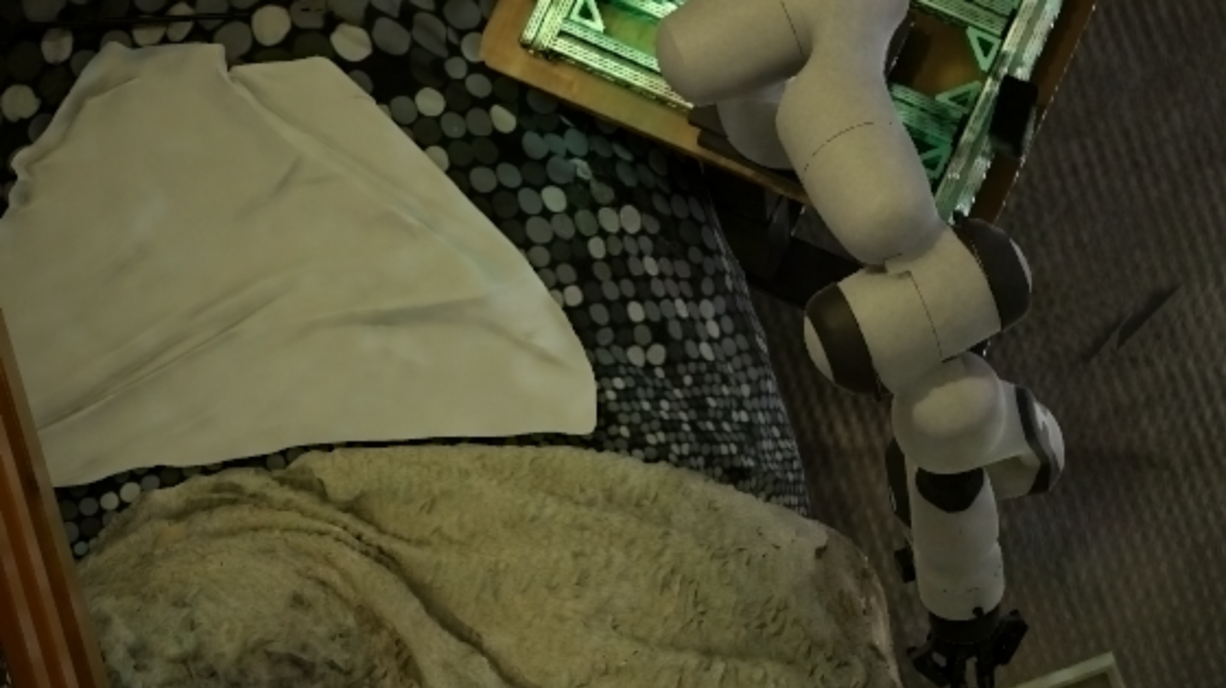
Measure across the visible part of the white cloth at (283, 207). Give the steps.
Actual size ≈ 40.7 cm
Opposite edges: (269, 63), (308, 443)
Apparent size = √((308 − 269)² + (443 − 63)²) = 382 px
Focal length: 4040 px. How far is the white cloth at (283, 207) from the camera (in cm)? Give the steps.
Depth = focal length × actual size / apparent size = 4040 × 40.7 / 382 = 430.4 cm
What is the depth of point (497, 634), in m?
4.143
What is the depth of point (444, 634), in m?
4.132
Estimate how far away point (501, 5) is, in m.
4.318
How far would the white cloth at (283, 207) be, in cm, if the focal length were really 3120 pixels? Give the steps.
Depth = focal length × actual size / apparent size = 3120 × 40.7 / 382 = 332.4 cm
